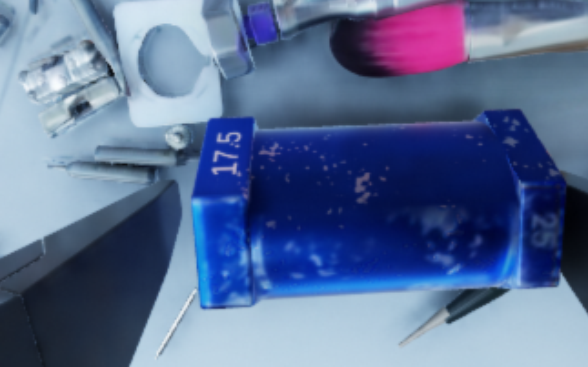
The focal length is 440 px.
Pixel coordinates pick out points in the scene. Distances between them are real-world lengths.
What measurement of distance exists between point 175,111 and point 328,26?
0.149ft

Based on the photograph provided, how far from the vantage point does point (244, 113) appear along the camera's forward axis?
0.383 feet

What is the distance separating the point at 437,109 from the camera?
115 millimetres

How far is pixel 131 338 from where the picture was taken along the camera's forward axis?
92mm

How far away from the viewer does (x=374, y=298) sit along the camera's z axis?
135 mm

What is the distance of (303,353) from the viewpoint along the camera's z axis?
0.141 metres

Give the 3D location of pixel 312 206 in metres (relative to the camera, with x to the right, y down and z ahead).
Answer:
(0.004, 0.003, 0.085)

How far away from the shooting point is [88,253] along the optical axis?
7.6 centimetres

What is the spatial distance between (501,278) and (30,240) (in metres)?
0.121

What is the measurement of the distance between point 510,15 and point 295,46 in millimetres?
53

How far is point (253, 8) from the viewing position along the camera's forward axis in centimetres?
9.6

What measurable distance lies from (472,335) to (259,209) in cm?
8.9

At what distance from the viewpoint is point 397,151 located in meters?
0.089

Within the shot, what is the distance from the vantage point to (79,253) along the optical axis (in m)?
0.074

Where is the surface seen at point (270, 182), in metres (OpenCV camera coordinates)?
(-0.004, -0.001, 0.087)

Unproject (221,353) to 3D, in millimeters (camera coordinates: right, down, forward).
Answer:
(-20, 47, 142)
